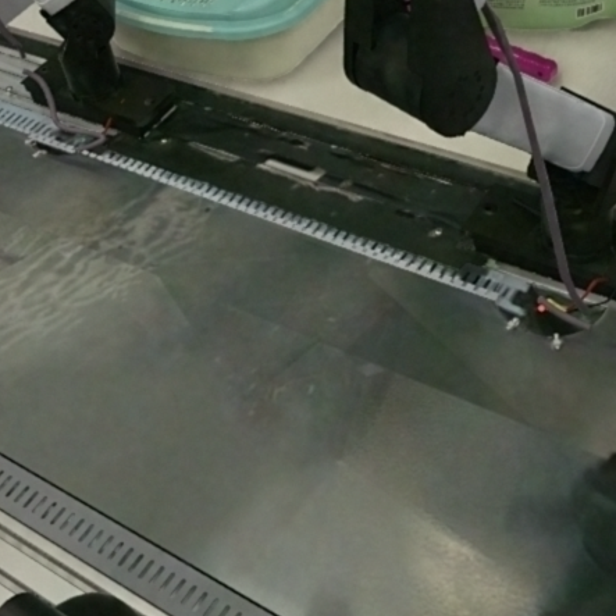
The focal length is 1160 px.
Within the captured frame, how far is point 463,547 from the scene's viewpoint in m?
0.919

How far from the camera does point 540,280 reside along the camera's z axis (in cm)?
109.1

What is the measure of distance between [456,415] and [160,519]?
10.24 inches

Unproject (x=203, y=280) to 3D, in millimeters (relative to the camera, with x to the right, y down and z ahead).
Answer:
(-103, -28, 1152)

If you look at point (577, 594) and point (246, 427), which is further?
point (246, 427)

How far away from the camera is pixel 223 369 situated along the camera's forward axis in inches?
42.21

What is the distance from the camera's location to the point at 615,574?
886mm

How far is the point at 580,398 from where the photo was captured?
99.2 cm

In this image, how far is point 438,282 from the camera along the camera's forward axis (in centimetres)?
110.1

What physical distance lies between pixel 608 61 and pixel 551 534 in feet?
1.968

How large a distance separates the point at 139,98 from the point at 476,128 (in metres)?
0.593

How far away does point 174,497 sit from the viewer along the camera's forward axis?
0.989 m

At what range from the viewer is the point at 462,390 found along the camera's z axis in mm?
1016

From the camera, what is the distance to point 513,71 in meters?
0.810

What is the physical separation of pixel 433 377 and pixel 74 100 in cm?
58.6

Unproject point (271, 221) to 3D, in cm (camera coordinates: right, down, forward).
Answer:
(-3.7, -8.8, 119.3)

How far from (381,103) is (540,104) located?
1.422 ft

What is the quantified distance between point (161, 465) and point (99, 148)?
486 millimetres

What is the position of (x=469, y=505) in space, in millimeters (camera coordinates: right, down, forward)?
(125, 152, 942)
